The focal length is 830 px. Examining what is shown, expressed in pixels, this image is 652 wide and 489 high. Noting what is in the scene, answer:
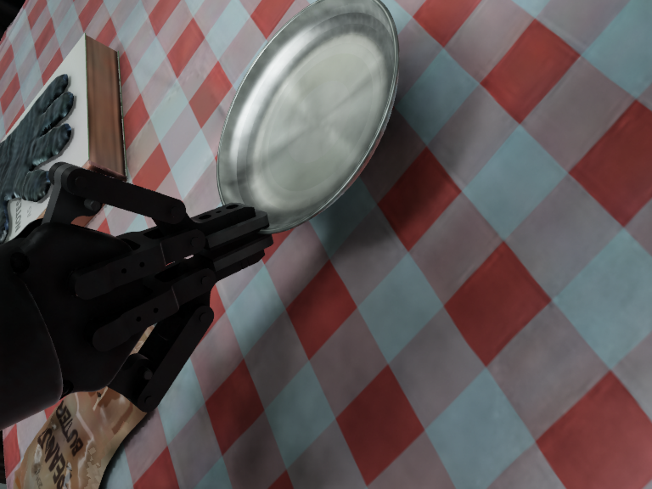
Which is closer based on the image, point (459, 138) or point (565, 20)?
point (565, 20)

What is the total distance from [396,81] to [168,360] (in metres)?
0.172

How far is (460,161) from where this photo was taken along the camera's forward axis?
1.335 feet

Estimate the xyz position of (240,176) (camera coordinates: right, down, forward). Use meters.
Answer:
(-0.049, -0.039, 0.470)

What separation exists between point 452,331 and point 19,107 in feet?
2.381

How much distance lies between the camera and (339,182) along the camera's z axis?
409 mm

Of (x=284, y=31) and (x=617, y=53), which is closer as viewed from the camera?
(x=617, y=53)

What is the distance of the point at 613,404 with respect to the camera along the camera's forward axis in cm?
30.8

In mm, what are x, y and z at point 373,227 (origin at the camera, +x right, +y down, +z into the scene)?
(25, -9, 437)

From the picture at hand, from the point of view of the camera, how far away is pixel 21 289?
1.107 feet

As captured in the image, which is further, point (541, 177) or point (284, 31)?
point (284, 31)

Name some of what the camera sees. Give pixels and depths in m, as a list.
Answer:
- dark grey glove (23, 148): 0.748 m
- steel plate (265, 147): 0.470 m

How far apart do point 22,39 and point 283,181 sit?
71.1cm

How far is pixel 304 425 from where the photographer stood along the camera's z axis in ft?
1.396

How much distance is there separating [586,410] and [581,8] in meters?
0.186

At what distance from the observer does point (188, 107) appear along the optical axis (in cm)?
63.8

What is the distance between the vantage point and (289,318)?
0.463 m

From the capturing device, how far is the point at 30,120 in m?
0.759
